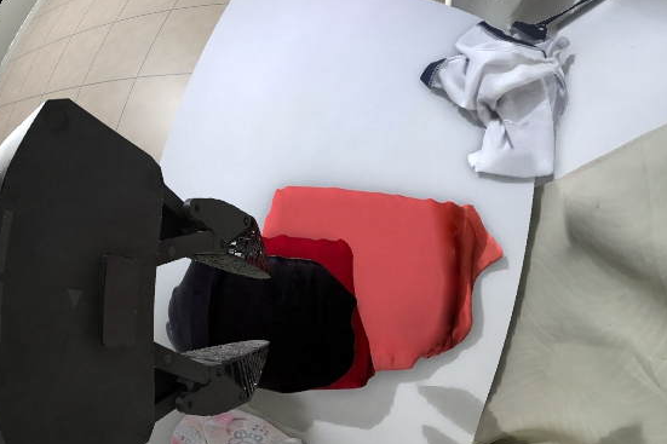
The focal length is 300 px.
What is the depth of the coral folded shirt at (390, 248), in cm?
30.8
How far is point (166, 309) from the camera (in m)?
0.286
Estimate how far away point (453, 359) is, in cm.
31.5
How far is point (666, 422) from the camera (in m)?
0.118
